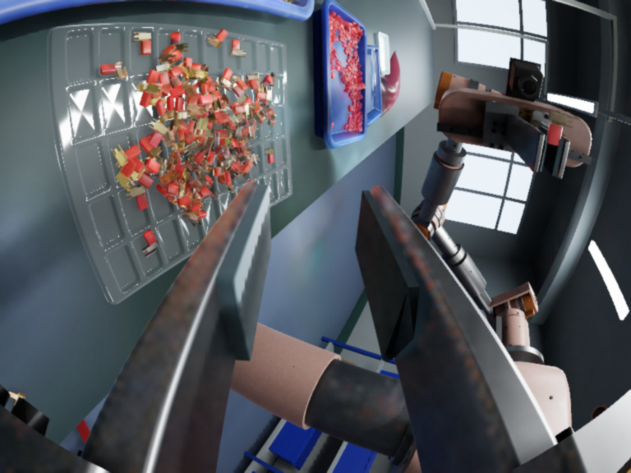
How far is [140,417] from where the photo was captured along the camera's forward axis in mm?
18

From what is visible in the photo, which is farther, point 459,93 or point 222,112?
point 222,112

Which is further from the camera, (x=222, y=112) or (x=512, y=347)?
(x=512, y=347)

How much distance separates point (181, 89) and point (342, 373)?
493 mm

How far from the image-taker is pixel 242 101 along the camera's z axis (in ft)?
0.81

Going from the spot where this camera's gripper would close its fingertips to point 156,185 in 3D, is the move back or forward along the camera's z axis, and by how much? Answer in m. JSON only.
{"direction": "forward", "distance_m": 0.103}

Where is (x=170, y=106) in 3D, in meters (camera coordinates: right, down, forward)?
(-0.110, -0.099, 0.173)

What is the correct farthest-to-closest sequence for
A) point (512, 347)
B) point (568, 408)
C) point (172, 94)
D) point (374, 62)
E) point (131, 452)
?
point (374, 62)
point (512, 347)
point (568, 408)
point (172, 94)
point (131, 452)

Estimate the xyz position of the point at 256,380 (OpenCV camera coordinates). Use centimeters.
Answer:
(-11.3, 27.7, 46.9)

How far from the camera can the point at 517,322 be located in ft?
1.72

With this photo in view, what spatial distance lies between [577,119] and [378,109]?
1.824 ft

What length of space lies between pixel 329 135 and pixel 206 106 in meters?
0.22

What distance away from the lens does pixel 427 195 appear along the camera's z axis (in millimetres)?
482

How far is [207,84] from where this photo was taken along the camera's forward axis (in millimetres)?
199

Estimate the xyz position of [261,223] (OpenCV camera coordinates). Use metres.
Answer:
(-0.013, -0.003, 0.065)

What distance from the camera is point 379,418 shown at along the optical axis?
385 millimetres

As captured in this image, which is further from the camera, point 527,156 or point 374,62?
point 374,62

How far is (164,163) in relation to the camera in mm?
187

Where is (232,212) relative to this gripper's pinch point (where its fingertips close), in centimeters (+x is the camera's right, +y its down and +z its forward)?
(-1.8, 0.0, -2.4)

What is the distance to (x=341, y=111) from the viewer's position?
1.483 feet

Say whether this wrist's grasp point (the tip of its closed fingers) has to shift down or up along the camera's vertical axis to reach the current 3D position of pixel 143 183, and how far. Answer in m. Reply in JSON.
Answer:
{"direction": "up", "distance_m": 0.034}

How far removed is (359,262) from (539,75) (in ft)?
0.66

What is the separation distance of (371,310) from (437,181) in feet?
1.47

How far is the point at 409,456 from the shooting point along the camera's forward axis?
0.31 meters

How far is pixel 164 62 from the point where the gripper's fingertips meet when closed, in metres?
0.18

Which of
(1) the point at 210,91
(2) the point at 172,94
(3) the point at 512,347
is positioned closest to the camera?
(2) the point at 172,94

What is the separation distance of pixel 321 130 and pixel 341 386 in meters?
0.43
